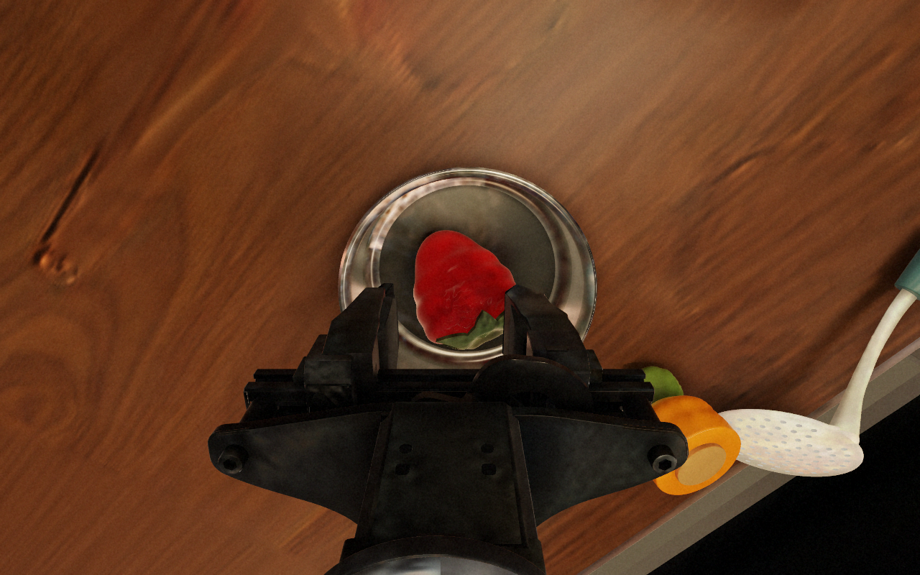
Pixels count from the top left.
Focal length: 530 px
(1) My fingers vs the white ladle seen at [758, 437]: how far apart, left to right? (in m) Round it.
Solution: 0.13 m to the right.
(2) In the wrist camera image, does the gripper need to move up or down to point straight at the white ladle?
Solution: Down.
(3) Relative to the claw's center line in the wrist camera, how far up or down is the red strawberry? (in m) Round it.
Solution: 0.01 m up.
(4) What's the forward offset of the white ladle from the fingertips along the tool axis? (in m) Round it.
Solution: Roughly 0.03 m.
